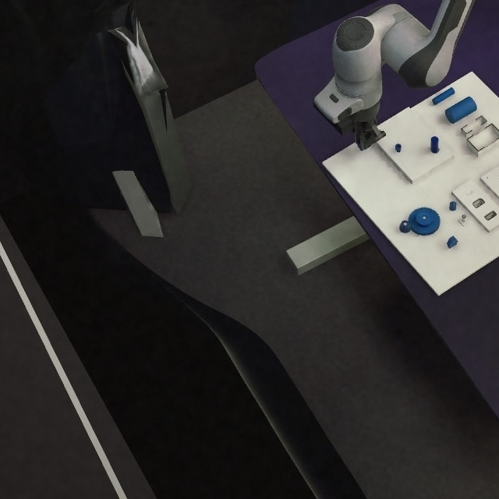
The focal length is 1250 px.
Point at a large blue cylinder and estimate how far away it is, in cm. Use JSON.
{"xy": [465, 109], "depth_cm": 255.5}
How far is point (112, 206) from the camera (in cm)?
356.5
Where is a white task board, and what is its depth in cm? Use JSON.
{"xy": [490, 152], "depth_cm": 252.8}
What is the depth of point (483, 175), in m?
2.491
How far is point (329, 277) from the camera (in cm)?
339.7
